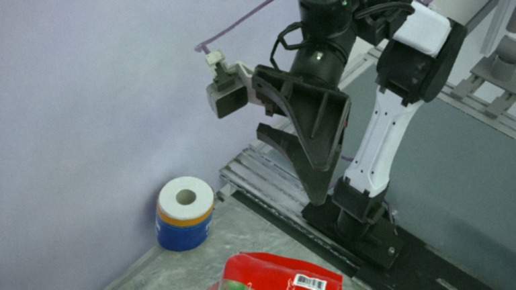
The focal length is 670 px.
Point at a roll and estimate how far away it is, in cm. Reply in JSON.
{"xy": [191, 201], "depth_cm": 122.0}
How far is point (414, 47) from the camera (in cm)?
94.1
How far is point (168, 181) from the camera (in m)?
1.236
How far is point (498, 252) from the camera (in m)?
1.274
